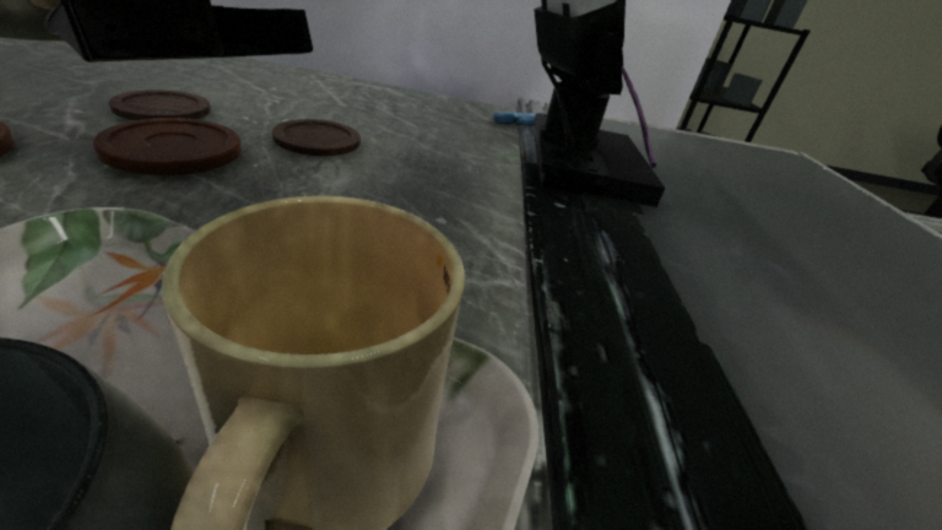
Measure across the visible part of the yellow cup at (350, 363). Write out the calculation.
Real span ≈ 6.6 cm
Edges: (185, 363), (447, 363)
Apparent span = 447 − 185 = 262 px
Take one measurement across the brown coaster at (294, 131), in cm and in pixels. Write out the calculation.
Real span ≈ 8.8 cm
Edges: (272, 137), (360, 137)
Apparent span = 360 − 272 = 88 px
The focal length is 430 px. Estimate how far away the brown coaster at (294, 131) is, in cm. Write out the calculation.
Depth = focal length × real span / apparent span = 430 × 8.8 / 88 = 43.0 cm
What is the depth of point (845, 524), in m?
0.19
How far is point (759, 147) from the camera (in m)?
0.76
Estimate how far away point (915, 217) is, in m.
0.60
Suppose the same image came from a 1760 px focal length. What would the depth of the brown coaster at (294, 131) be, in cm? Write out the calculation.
Depth = focal length × real span / apparent span = 1760 × 8.8 / 88 = 176.0 cm
